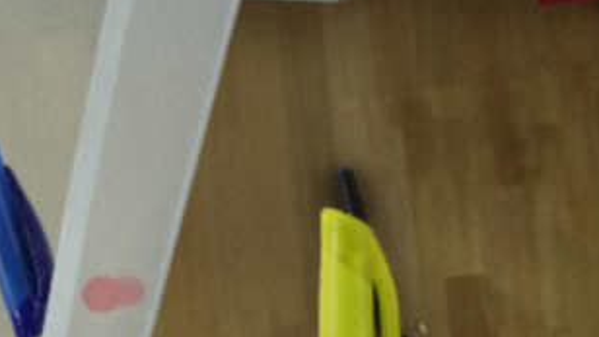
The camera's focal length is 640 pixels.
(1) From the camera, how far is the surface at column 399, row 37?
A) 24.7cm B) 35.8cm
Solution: B) 35.8cm
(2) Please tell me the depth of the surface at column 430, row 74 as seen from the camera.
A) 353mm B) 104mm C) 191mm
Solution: A) 353mm
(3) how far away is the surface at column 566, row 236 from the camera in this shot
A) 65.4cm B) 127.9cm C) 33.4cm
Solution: C) 33.4cm
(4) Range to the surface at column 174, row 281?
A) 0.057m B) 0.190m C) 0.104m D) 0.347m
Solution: D) 0.347m
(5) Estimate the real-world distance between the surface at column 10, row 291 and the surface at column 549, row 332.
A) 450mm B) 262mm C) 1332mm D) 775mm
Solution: B) 262mm
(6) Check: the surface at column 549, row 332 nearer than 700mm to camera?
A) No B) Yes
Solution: B) Yes
